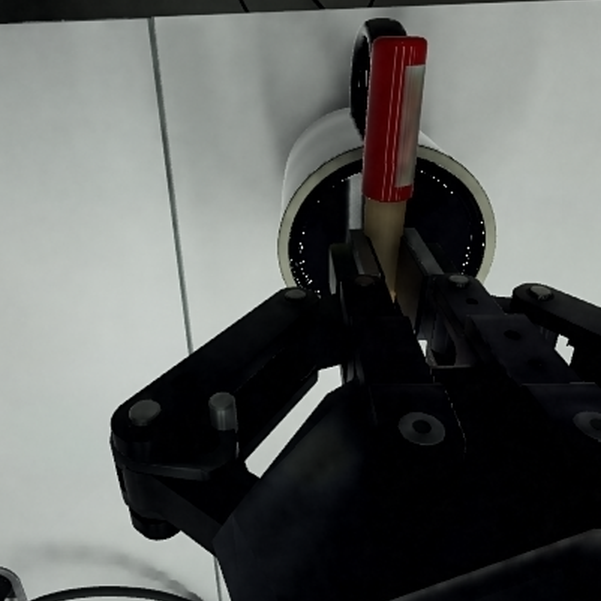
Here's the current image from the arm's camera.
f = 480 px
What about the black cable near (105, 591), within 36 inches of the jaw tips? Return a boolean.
True
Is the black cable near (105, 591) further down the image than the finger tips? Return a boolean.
True
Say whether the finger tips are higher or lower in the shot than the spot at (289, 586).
Higher
